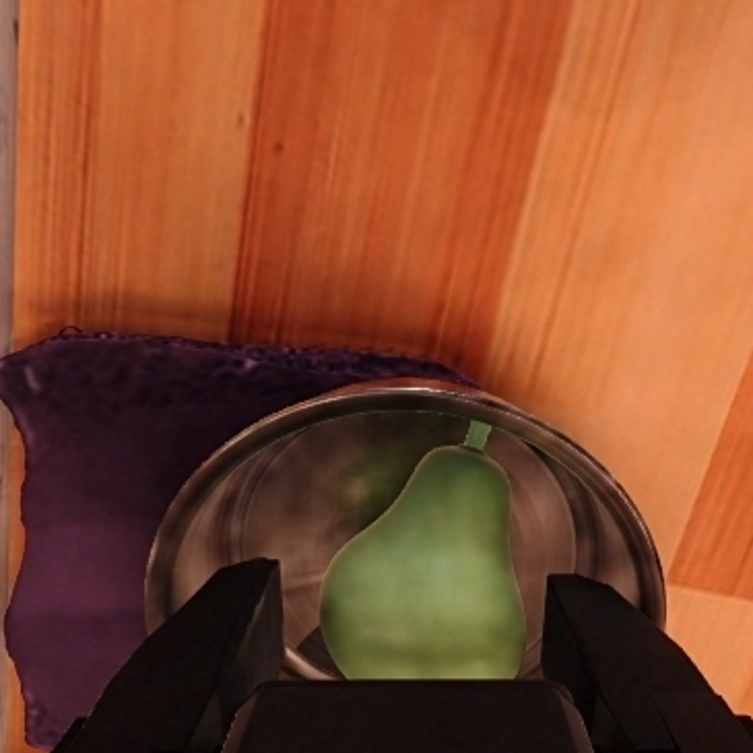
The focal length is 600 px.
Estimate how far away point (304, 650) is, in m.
0.149
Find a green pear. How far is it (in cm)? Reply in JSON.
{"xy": [456, 595], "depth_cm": 10.3}
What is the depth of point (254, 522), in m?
0.137
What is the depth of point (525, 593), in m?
0.142
